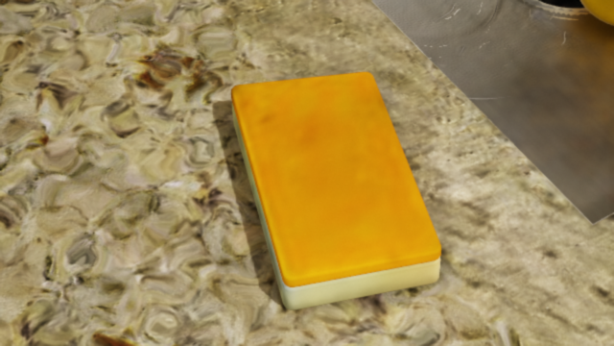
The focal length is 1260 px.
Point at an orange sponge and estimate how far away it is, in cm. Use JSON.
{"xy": [381, 232], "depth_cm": 53.7}
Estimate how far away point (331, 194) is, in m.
0.549
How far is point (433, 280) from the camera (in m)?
0.545
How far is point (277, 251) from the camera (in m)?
0.529
